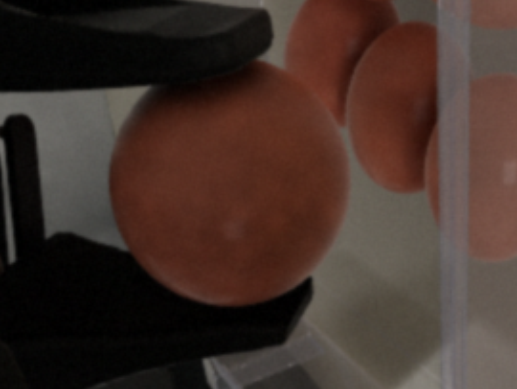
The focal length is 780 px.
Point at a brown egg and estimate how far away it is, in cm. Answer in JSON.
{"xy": [213, 198], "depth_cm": 11.4}
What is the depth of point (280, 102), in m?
0.125
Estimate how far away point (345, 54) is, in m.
0.259
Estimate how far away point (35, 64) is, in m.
0.120
